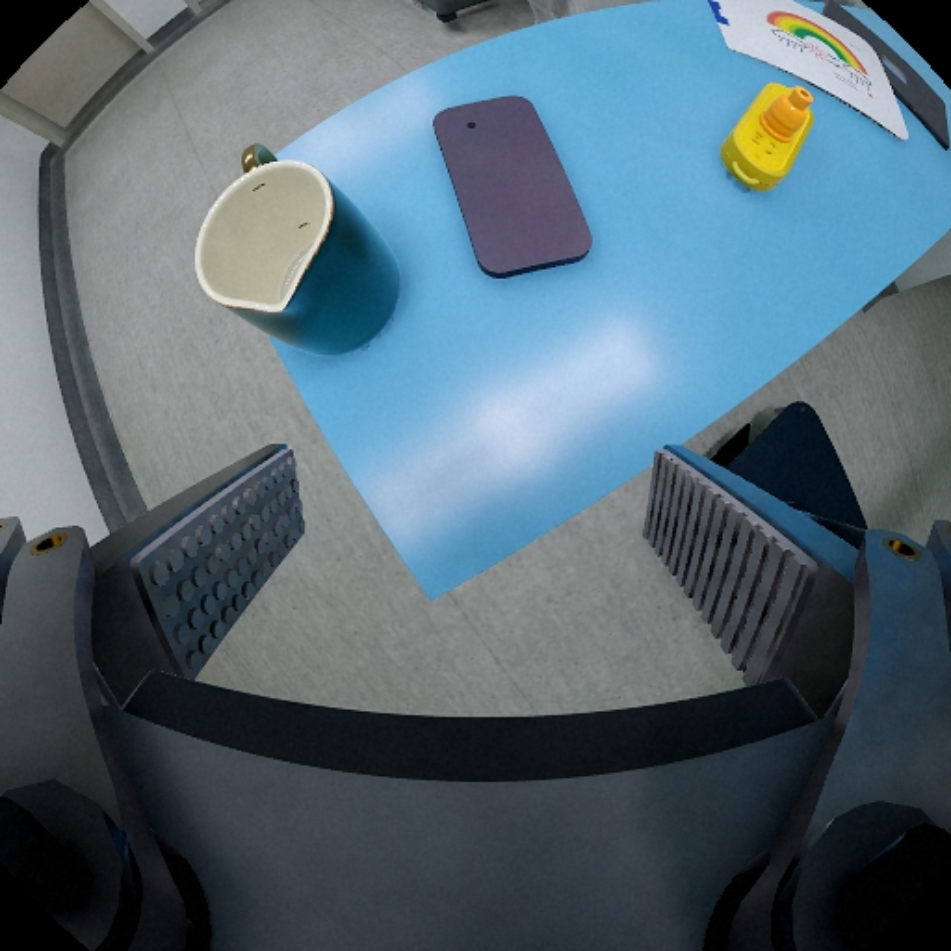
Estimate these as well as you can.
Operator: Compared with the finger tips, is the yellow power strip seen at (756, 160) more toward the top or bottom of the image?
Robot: The yellow power strip seen at (756, 160) is closer to the top edge than the finger tips.
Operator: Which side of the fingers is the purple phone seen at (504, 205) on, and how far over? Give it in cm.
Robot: Laterally, the purple phone seen at (504, 205) lies away from the gripper tips by 1.8 centimeters to the right.
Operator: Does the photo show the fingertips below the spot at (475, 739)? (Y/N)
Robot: N.
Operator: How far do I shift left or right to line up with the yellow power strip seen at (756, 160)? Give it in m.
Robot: I need to move sideways to line up with the yellow power strip seen at (756, 160), and the move is 0.221 meters to the right.
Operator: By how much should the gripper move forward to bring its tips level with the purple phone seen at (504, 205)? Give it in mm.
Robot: The forward offset of the purple phone seen at (504, 205) from the gripper's fingertips along the gripper's axis is 200 millimeters.
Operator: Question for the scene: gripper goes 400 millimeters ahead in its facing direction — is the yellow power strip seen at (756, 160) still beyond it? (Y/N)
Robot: N
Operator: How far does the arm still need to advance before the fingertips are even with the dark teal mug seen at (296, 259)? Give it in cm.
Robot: Moving straight along its axis, the tool tip reaches the level of the dark teal mug seen at (296, 259) after 20.9 centimeters.
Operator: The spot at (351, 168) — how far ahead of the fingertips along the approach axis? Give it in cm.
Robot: The fingertips would come level with the spot at (351, 168) after a forward move of 23.5 centimeters.
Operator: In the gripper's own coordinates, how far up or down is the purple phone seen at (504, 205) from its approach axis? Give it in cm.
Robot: In the tool frame, the vertical correction needed to align with the purple phone seen at (504, 205) is 13.1 centimeters up.
